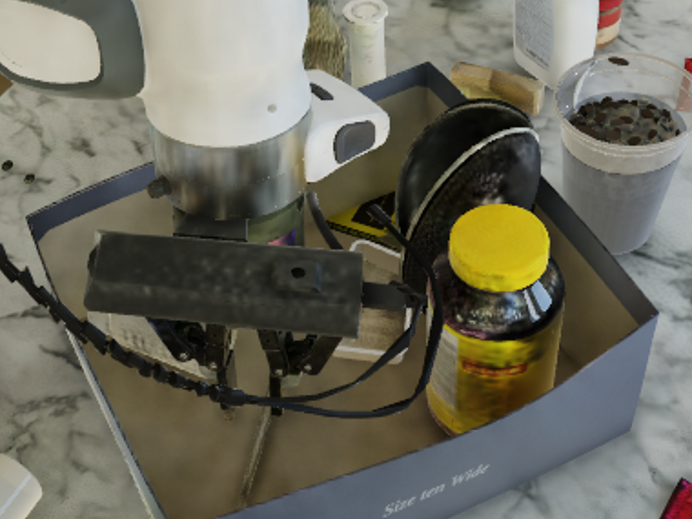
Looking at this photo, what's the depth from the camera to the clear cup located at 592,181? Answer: 824 millimeters
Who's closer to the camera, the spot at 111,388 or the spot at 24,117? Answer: the spot at 111,388
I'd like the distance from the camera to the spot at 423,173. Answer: 822 millimeters
